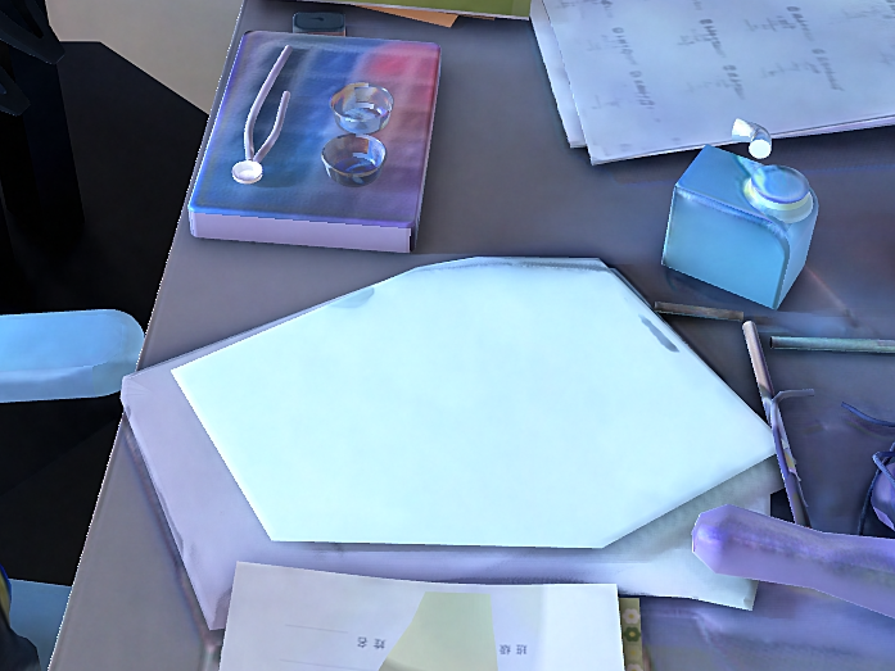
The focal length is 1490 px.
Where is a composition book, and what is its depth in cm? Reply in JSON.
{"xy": [321, 645], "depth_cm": 69.5}
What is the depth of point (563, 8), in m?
1.12
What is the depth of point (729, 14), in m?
1.11
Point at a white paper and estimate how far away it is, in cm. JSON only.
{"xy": [502, 418], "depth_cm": 81.5}
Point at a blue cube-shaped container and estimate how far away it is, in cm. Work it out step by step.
Position in the image: (718, 232)
Opposite edges: (670, 207), (808, 245)
Size in pixels = √((808 − 670)² + (245 − 207)²) = 143 px
Physical size ≈ 8.9 cm
Depth = focal length × physical size ÷ size in pixels = 1490 × 8.9 ÷ 143 = 92.7 cm
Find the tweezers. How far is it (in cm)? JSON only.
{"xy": [244, 169], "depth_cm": 94.7}
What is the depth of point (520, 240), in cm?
94.3
